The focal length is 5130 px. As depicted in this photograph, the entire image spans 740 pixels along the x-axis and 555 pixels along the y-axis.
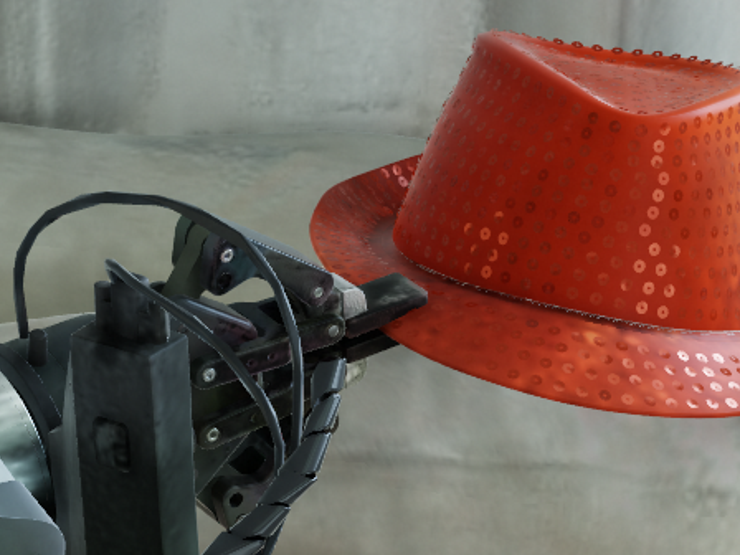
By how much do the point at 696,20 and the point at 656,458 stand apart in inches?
10.72

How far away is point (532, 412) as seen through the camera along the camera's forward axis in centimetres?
201.1

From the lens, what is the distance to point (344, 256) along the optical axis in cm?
195.4

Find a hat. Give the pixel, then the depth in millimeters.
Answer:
[605,240], 1900 millimeters

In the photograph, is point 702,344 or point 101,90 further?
point 101,90

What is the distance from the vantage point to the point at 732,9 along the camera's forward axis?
2195mm

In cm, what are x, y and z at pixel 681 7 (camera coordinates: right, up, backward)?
(13.2, 11.5, -217.9)

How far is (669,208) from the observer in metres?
1.91

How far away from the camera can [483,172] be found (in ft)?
6.32

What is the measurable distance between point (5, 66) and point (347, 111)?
0.15 meters

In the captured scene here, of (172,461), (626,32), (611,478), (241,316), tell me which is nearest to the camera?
(172,461)

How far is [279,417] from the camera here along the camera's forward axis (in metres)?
1.88

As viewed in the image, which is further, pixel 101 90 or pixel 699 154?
pixel 101 90

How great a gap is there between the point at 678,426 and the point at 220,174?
30.3 centimetres

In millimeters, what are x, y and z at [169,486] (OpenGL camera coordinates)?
(-68, -71, -1748)

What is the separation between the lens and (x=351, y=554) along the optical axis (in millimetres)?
1992

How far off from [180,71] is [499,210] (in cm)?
37.0

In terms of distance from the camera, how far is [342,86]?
7.378 ft
